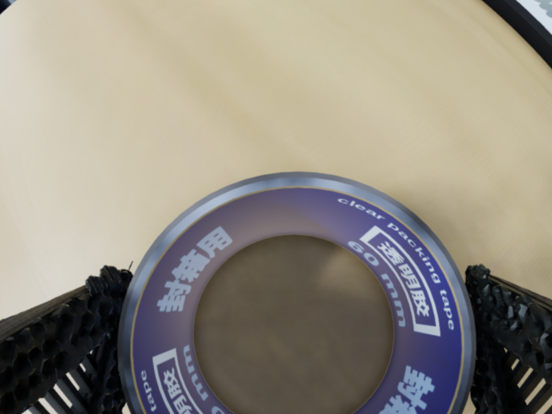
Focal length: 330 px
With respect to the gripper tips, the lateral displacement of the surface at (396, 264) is 2.9 cm right.
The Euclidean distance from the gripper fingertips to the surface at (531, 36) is 22.6 cm.
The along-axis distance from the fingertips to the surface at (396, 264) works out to 1.2 cm.
